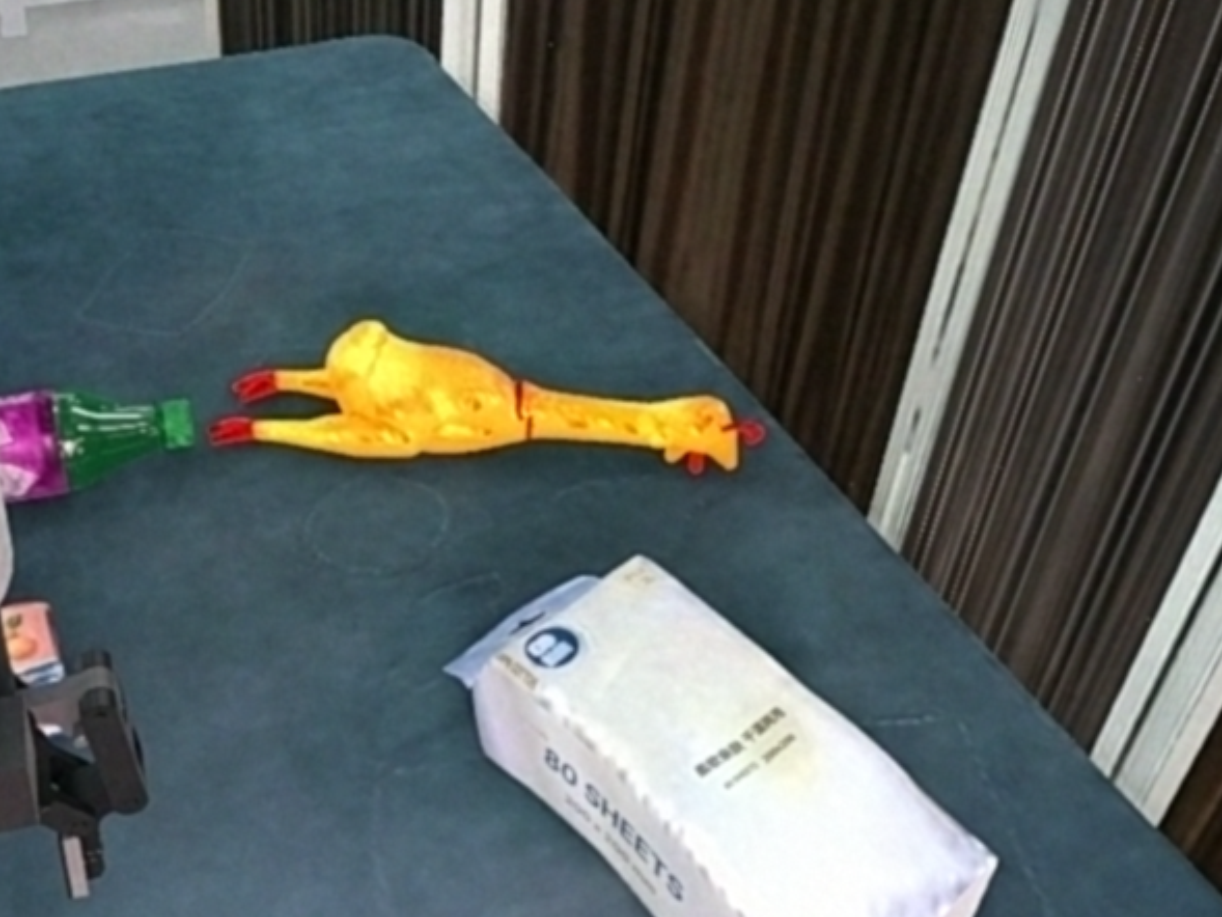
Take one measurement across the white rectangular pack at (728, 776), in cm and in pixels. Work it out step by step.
Real size ≈ 12.4 cm
Opposite edges: (626, 879), (813, 693)
Size in the image = √((813 - 626)² + (879 - 693)²) = 264 px
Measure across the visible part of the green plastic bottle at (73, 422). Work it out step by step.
Real size ≈ 6.0 cm
Opposite edges: (69, 388), (83, 487)
Size in the image = √((83 - 69)² + (487 - 388)²) = 100 px
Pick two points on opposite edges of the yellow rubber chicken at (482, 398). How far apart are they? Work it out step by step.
Real size ≈ 31.6 cm
Opposite edges: (246, 378), (730, 419)
Size in the image = √((730 - 246)² + (419 - 378)²) = 486 px
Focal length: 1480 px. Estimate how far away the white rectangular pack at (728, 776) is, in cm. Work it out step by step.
Depth = focal length · real size / size in the image = 1480 · 12.4 / 264 = 69.5 cm
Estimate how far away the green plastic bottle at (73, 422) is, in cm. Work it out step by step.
Depth = focal length · real size / size in the image = 1480 · 6.0 / 100 = 88.8 cm
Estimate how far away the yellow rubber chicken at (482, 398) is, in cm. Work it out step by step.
Depth = focal length · real size / size in the image = 1480 · 31.6 / 486 = 96.2 cm
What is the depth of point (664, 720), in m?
0.689
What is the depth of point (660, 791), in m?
0.660
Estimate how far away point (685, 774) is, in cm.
66.7
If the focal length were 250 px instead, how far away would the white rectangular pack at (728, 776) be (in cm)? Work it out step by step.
Depth = focal length · real size / size in the image = 250 · 12.4 / 264 = 11.7 cm
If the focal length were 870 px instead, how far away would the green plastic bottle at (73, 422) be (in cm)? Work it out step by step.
Depth = focal length · real size / size in the image = 870 · 6.0 / 100 = 52.2 cm
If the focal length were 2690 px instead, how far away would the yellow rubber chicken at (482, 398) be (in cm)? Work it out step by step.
Depth = focal length · real size / size in the image = 2690 · 31.6 / 486 = 174.9 cm
